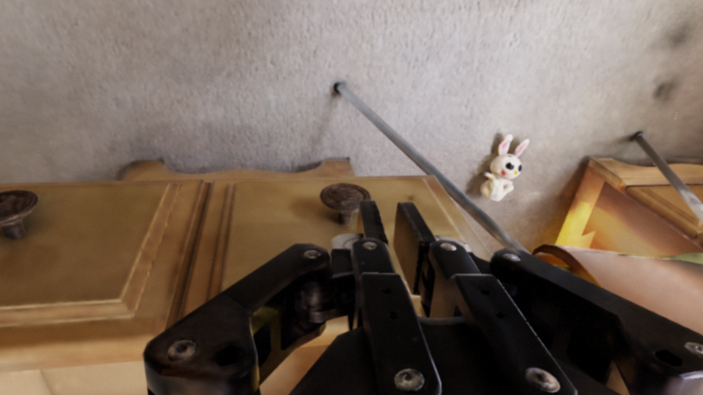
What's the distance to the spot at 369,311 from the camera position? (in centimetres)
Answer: 9.3
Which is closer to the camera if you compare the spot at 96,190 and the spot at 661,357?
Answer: spot at 661,357
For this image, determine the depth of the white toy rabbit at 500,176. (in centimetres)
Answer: 81.4
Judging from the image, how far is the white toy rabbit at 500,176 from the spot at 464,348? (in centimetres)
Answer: 77.3
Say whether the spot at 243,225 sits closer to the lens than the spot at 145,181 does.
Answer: yep
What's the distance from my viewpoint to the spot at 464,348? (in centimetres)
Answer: 9.3
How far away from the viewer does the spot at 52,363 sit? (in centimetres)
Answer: 17.7
